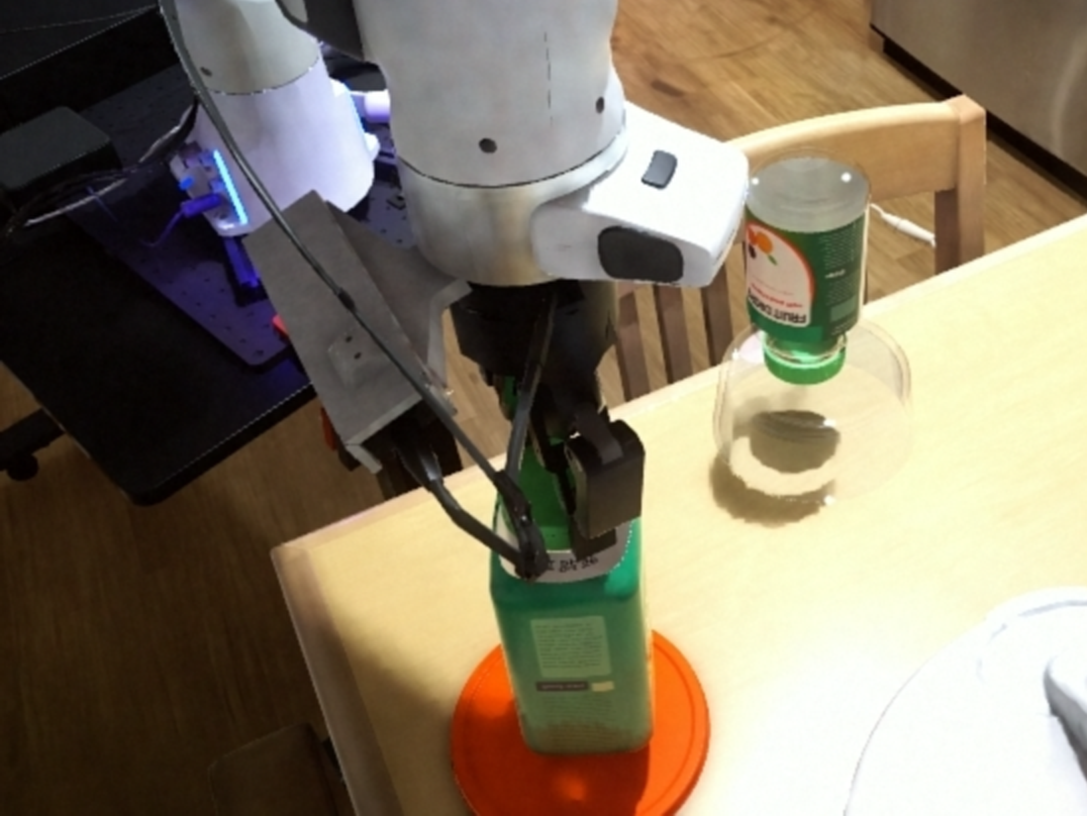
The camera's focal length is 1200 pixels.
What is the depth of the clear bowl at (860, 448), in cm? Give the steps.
Real span ≈ 14.4 cm
Opposite edges: (713, 419), (914, 405)
Span in the image = √((914 − 713)² + (419 − 405)²) = 201 px
Depth = focal length × real span ÷ span in the image = 1200 × 14.4 ÷ 201 = 86.0 cm
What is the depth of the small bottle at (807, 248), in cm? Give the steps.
Real span ≈ 15.3 cm
Opposite edges: (807, 146), (807, 366)
Span in the image = 366 − 146 = 220 px
Depth = focal length × real span ÷ span in the image = 1200 × 15.3 ÷ 220 = 83.5 cm
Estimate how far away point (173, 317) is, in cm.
111.6
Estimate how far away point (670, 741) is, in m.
0.718
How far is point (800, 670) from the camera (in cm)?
75.5
